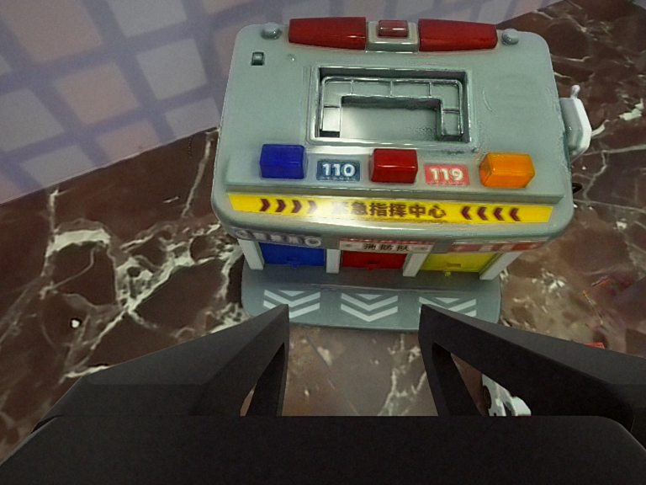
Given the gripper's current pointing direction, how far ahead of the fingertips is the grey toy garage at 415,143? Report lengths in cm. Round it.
Around 13 centimetres to go.
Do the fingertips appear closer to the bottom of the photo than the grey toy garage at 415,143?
Yes.
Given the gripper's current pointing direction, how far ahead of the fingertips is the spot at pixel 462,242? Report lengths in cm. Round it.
Around 10 centimetres to go.
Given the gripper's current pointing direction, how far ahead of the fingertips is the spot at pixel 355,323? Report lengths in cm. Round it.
Around 16 centimetres to go.
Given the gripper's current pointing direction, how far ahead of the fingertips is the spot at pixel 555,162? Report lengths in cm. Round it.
Around 13 centimetres to go.
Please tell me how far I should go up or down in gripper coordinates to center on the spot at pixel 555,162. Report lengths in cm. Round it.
Move 4 centimetres up.
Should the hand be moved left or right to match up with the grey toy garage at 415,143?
Right!
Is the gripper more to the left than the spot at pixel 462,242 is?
yes
